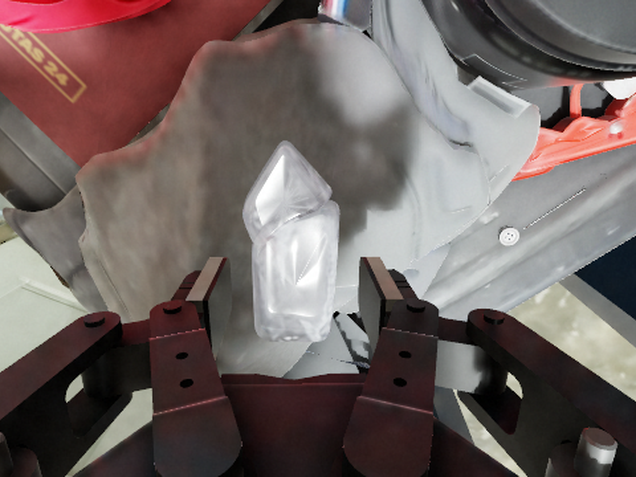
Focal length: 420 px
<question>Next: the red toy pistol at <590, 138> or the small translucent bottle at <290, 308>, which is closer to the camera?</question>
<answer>That's the small translucent bottle.</answer>
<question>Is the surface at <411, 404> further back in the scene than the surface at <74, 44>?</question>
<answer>Nope.</answer>
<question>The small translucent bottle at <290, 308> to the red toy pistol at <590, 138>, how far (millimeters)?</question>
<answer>I get 178 millimeters.</answer>
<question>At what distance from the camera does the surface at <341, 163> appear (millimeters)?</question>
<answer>Approximately 179 millimeters.</answer>
